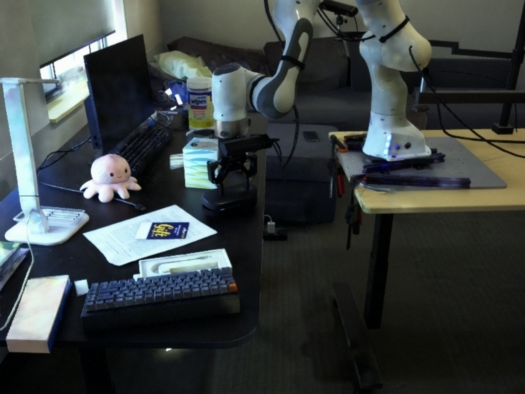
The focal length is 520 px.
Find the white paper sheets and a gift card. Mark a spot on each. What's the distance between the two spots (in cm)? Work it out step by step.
White paper sheets: at (109, 241), depth: about 134.8 cm
Gift card: at (146, 230), depth: about 139.3 cm
Difference in the image plane: about 8.9 cm
Depth difference = 139.3 - 134.8 = 4.5 cm
Total distance = sqrt(difference in the image plane^2 + depth difference^2) = sqrt(8.9^2 + 4.5^2) = 10.0 cm
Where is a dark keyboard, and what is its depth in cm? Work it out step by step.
Pixel: (117, 297)
Opposite edges: (83, 308), (237, 289)
Span in the image = sqrt((237 - 83)^2 + (308 - 289)^2) = 155 px
Physical span: about 30.4 cm
Depth = focal length * physical span / span in the image = 520 * 30.4 / 155 = 102.0 cm
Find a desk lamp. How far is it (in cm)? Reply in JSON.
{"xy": [26, 171], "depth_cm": 130.0}
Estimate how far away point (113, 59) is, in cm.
173.6
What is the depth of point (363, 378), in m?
1.762
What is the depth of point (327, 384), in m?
1.870
